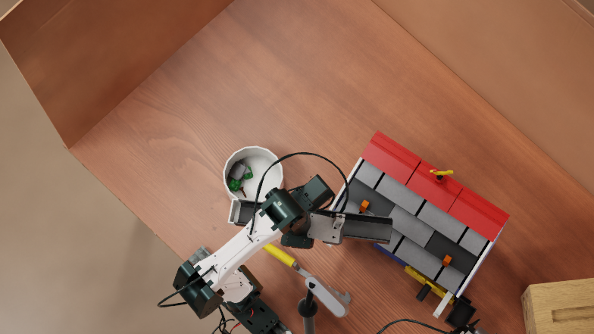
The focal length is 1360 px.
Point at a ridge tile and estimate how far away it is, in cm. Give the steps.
Position in the image: (447, 187)
Edges: (413, 172), (455, 199)
Apparent span = √((455 - 413)² + (199 - 172)²) = 50 px
Physical span ≈ 11.1 cm
Depth = focal length × physical span / apparent span = 1360 × 11.1 / 50 = 301.9 cm
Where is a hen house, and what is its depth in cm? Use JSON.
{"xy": [483, 227], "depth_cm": 301.4}
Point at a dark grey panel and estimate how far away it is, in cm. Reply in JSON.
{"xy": [437, 241], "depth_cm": 304.8}
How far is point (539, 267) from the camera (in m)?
3.231
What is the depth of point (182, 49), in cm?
338.1
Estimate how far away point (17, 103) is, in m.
4.119
